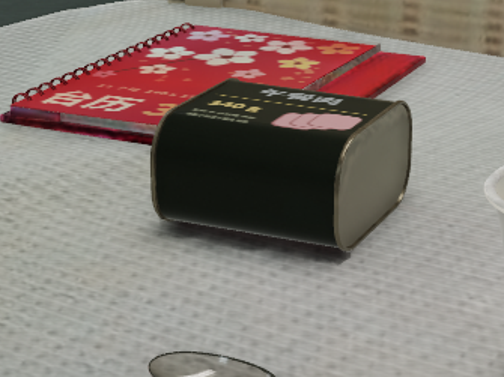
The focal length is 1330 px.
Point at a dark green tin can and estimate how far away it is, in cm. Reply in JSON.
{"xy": [328, 144], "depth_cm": 55.3}
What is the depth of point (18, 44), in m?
0.881
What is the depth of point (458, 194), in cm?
64.2
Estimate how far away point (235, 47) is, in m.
0.851
